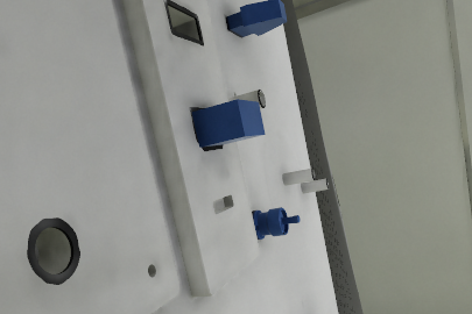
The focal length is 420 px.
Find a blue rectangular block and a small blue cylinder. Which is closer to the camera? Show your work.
Blue rectangular block: pixel (226, 119), depth ≈ 13.6 cm
Small blue cylinder: pixel (280, 221), depth ≈ 19.0 cm
Compare the depths: 13.6 < 19.0
Closer: blue rectangular block
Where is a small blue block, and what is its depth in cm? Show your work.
Pixel: (268, 20)
Edges: (227, 25), (285, 13)
Size in the image = √((285 − 227)² + (25 − 13)²) = 59 px
Real size ≈ 2.8 cm
Depth = focal length × real size ÷ size in the image = 420 × 2.8 ÷ 59 = 19.9 cm
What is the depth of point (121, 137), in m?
0.104
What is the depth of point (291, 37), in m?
0.357
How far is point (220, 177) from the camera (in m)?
0.153
